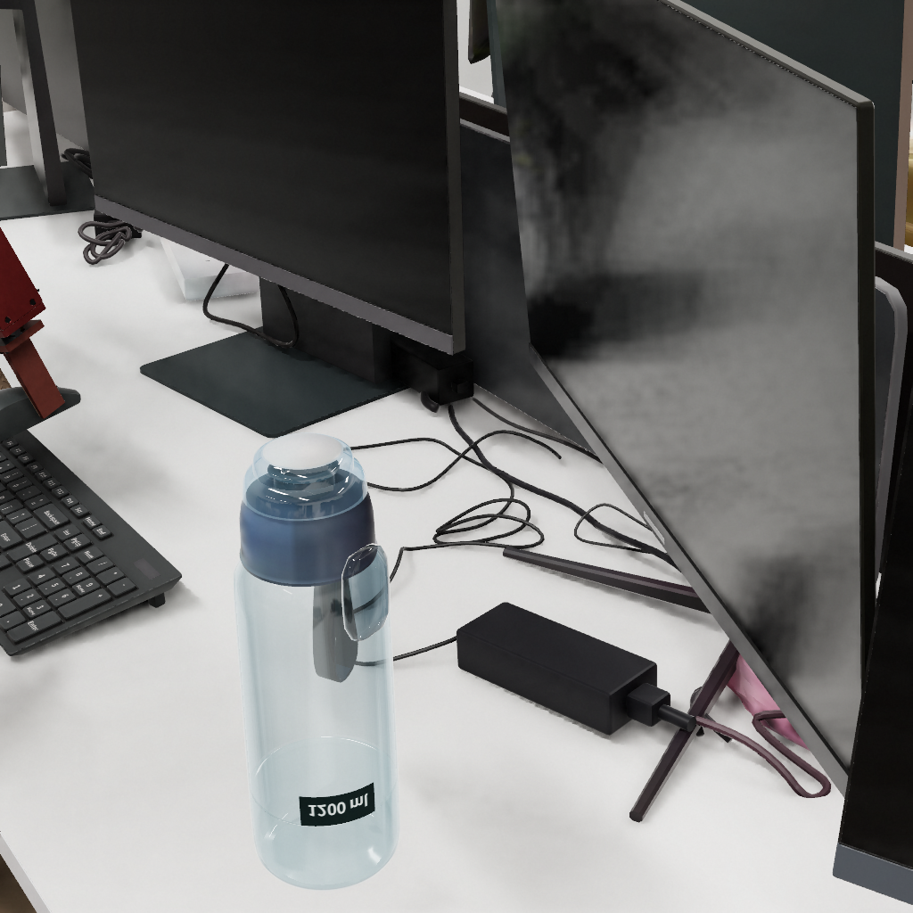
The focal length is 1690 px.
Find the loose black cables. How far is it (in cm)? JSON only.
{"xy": [446, 526], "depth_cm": 133.6}
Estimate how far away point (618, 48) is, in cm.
99.4
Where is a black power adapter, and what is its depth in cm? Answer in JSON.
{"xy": [623, 678], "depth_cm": 109.2}
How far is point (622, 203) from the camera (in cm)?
105.1
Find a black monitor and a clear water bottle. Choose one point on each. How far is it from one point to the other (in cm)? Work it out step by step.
Black monitor: at (760, 421), depth ≈ 88.5 cm
Clear water bottle: at (342, 751), depth ≈ 92.3 cm
Difference in the image plane ≈ 28.4 cm
Depth difference = 92.3 − 88.5 = 3.8 cm
Distance = √(difference in the image plane² + depth difference²) = √(28.4² + 3.8²) = 28.7 cm
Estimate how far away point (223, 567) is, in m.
1.307
